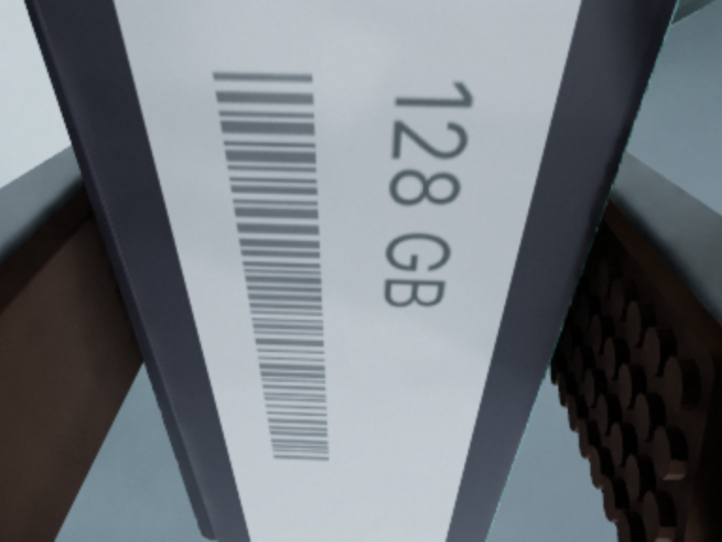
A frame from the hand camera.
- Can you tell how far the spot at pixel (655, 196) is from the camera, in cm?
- 7.2 cm
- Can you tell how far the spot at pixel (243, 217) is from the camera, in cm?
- 6.3 cm
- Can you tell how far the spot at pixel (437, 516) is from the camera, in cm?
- 10.7 cm
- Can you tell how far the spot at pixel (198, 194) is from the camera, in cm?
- 6.1 cm
